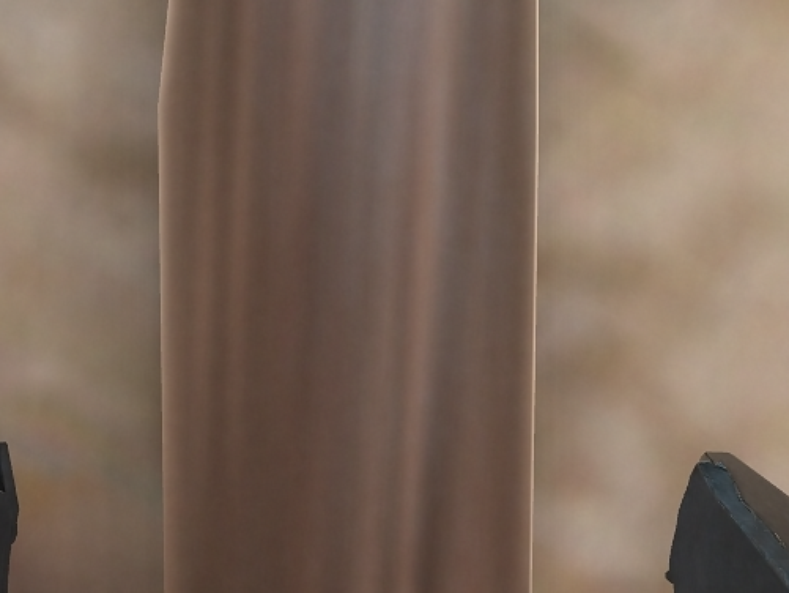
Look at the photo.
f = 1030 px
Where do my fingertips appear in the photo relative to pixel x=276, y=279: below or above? In the photo, the fingertips are below pixel x=276, y=279.
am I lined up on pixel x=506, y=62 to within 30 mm no
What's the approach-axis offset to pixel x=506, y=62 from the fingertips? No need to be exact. Still 2 cm.
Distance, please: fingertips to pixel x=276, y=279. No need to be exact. Pixel x=276, y=279 is 2 cm away.
